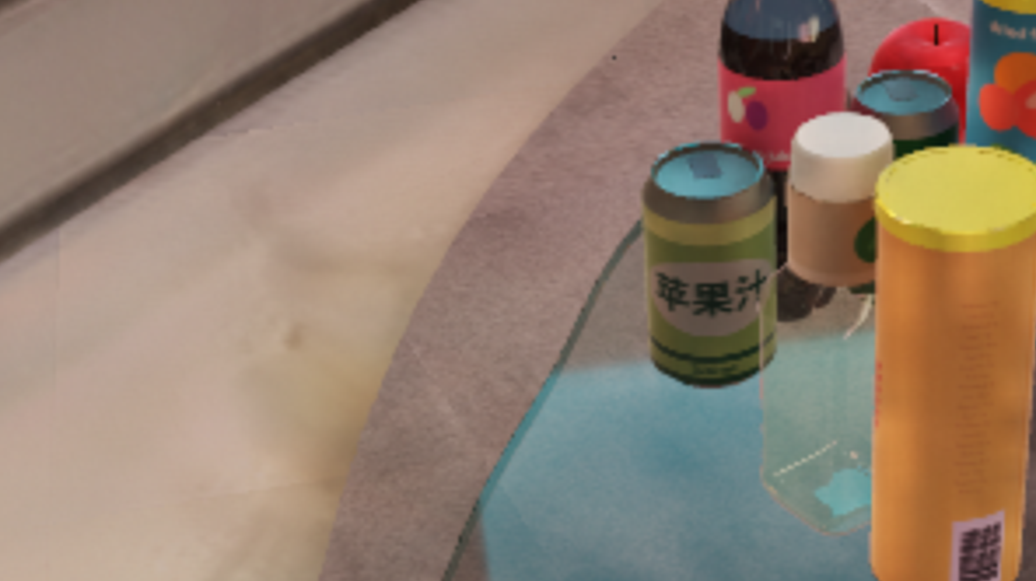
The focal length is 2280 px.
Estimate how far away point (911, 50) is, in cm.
130.5
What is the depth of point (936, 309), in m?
0.937
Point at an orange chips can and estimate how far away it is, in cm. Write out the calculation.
Pixel: (939, 355)
Edges: (875, 378), (1032, 380)
Size in the image = √((1032 − 875)² + (380 − 378)²) = 157 px
True size ≈ 6.5 cm
Distance from the camera = focal length × true size ÷ size in the image = 2280 × 6.5 ÷ 157 = 94.4 cm
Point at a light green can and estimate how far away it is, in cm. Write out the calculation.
Pixel: (726, 239)
Edges: (704, 140), (716, 388)
Size in the image = √((716 − 704)² + (388 − 140)²) = 248 px
True size ≈ 12.6 cm
Distance from the camera = focal length × true size ÷ size in the image = 2280 × 12.6 ÷ 248 = 115.8 cm
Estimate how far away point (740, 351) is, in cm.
116.7
